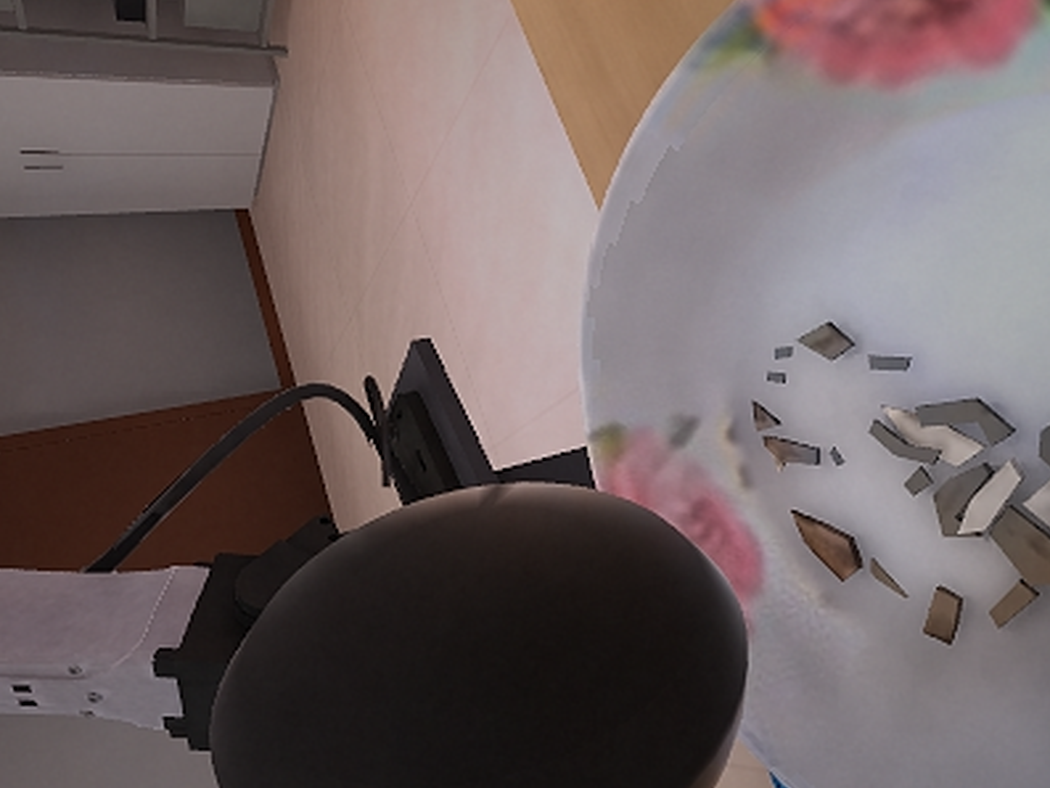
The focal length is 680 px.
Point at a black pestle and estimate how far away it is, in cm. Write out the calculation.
Pixel: (559, 630)
Edge pixels: (225, 674), (748, 674)
Span in the image = 748 - 225 = 523 px
Physical span ≈ 4.4 cm
Depth = focal length · physical span / span in the image = 680 · 4.4 / 523 = 5.7 cm
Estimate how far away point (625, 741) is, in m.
0.047
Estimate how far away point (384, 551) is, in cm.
7.3
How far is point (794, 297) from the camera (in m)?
0.183
